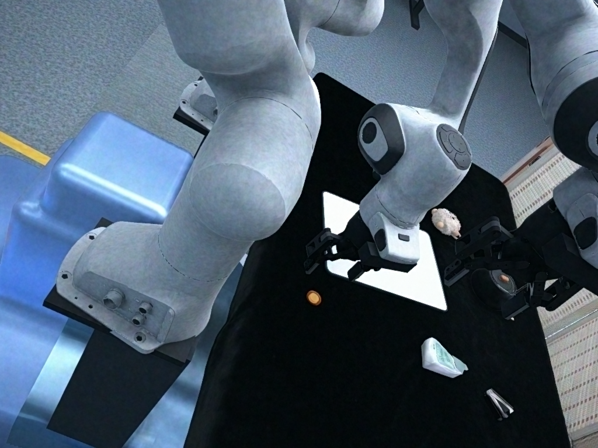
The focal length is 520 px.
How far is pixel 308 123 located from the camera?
1.800 ft

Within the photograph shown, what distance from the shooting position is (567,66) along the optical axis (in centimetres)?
46.3

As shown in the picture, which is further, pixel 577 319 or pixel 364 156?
pixel 577 319

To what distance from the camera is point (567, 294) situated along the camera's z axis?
0.606 m

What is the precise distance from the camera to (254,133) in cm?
47.9

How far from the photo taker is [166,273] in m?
0.656

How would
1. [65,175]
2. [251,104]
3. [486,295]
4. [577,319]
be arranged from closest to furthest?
1. [251,104]
2. [65,175]
3. [486,295]
4. [577,319]

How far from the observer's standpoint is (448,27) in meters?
0.718

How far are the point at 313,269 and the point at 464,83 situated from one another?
0.381m

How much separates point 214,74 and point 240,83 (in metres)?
0.027

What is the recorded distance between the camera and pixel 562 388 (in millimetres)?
1235

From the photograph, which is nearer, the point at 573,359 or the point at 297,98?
the point at 297,98

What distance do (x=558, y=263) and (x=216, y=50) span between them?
37.1 centimetres

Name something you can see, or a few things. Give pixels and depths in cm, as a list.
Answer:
- plush toy (445,221): 127.0 cm

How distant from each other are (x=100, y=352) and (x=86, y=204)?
0.818ft

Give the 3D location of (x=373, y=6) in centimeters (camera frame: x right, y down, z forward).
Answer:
(13.3, -38.9, 93.1)

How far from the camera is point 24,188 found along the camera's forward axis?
1265 mm

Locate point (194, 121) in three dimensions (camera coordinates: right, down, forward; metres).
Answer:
(-0.214, -0.211, 1.066)
